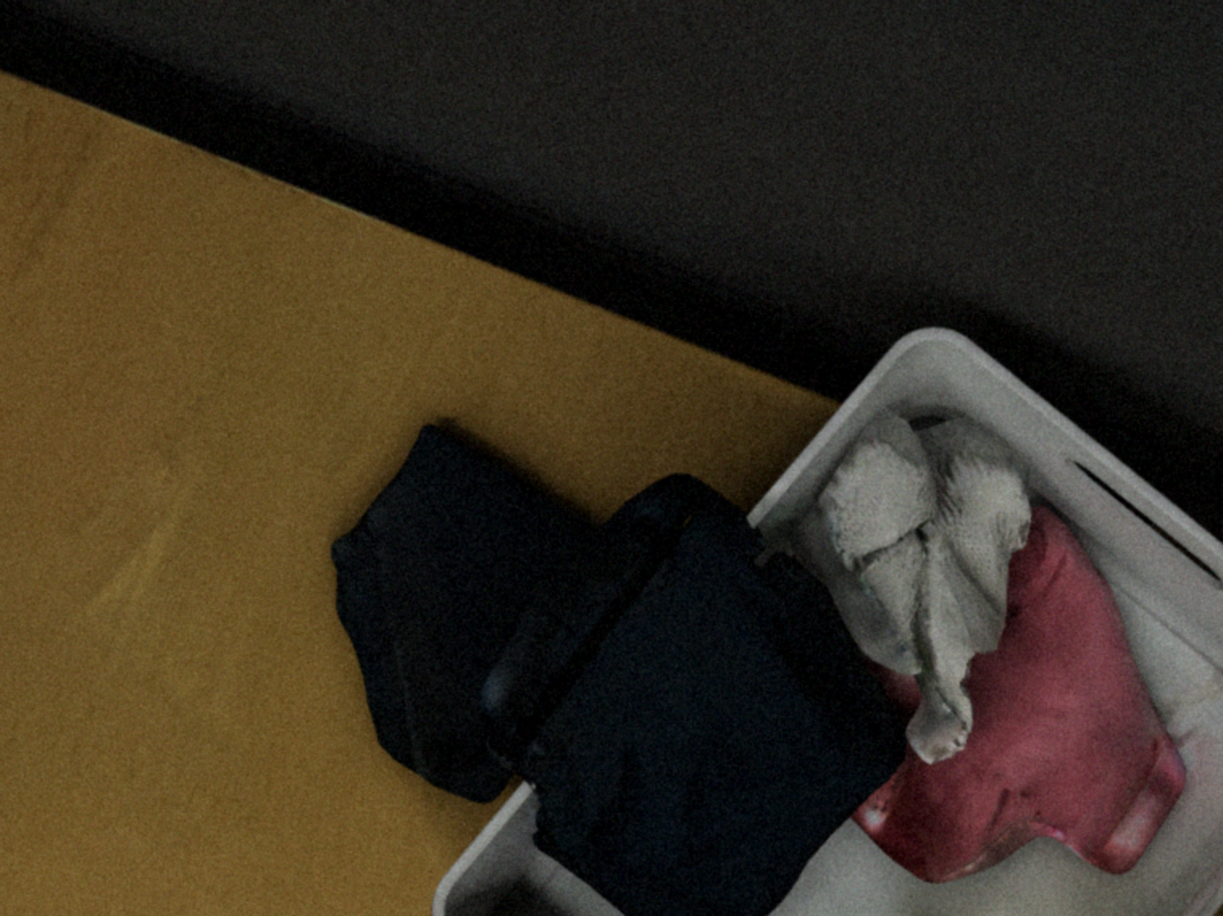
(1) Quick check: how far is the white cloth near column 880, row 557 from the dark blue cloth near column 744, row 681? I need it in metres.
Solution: 0.11 meters
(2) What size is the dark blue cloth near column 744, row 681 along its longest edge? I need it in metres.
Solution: 0.29 meters
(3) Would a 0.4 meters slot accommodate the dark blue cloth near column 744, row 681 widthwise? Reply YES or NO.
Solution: YES
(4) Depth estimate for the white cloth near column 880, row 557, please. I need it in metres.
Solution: 2.21 meters
